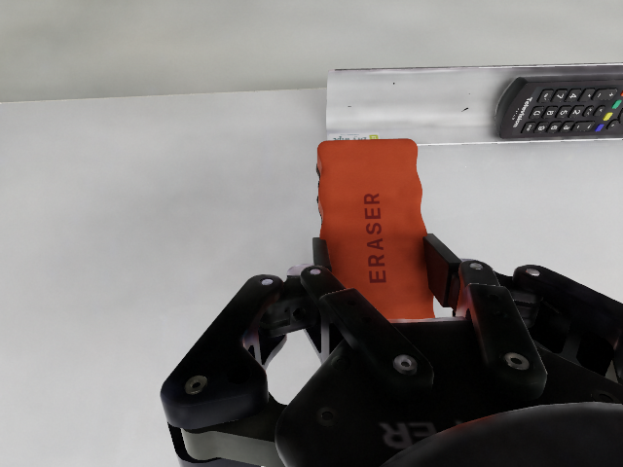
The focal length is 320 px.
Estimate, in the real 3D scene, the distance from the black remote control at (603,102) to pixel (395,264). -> ~26.2cm
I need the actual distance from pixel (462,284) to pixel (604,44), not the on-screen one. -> ~55.4cm
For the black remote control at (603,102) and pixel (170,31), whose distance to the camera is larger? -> pixel (170,31)
